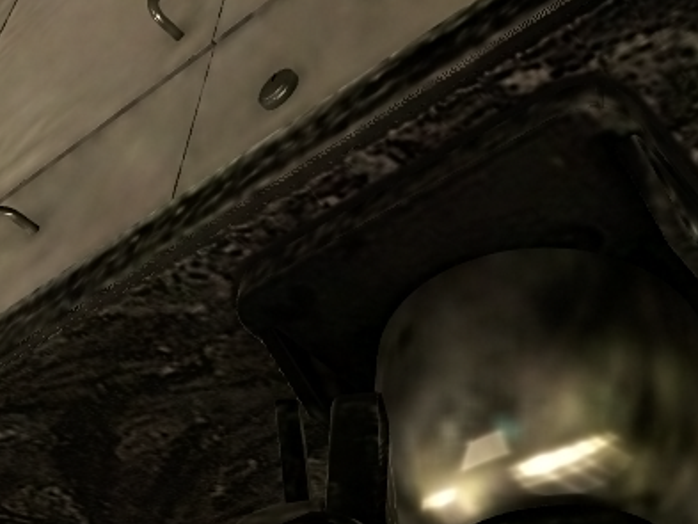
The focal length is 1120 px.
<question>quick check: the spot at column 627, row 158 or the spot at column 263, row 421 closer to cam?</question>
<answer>The spot at column 627, row 158</answer>
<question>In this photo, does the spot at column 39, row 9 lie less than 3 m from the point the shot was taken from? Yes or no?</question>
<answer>Yes</answer>
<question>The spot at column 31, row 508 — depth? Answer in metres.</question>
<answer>0.740 m</answer>
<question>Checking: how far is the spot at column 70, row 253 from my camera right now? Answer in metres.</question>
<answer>0.681 m</answer>
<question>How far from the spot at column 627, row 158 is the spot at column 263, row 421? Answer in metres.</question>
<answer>0.286 m</answer>
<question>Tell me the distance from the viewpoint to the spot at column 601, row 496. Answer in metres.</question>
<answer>0.451 m</answer>
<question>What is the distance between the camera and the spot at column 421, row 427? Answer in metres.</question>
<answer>0.481 m</answer>
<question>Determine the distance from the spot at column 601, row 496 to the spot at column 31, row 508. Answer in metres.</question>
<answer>0.427 m</answer>
